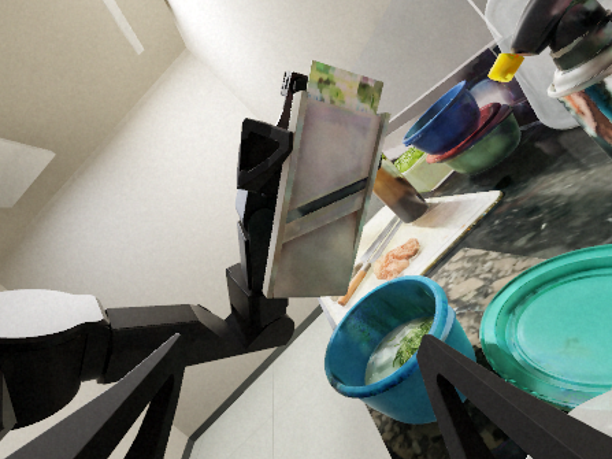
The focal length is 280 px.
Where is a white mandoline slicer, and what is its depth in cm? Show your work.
Location: (340, 154)
Edges: (297, 297), (350, 71)
Size in the image = √((350 − 297)² + (297 − 71)²) = 232 px
Real size ≈ 19.4 cm
Depth = focal length × real size / size in the image = 280 × 19.4 / 232 = 23.4 cm
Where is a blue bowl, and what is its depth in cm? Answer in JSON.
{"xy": [370, 326], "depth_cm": 40.7}
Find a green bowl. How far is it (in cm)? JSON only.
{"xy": [501, 134], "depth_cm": 59.7}
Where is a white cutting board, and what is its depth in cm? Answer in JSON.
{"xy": [449, 221], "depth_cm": 60.1}
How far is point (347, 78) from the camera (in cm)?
21.7
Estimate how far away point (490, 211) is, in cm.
52.4
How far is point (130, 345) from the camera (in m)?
0.353
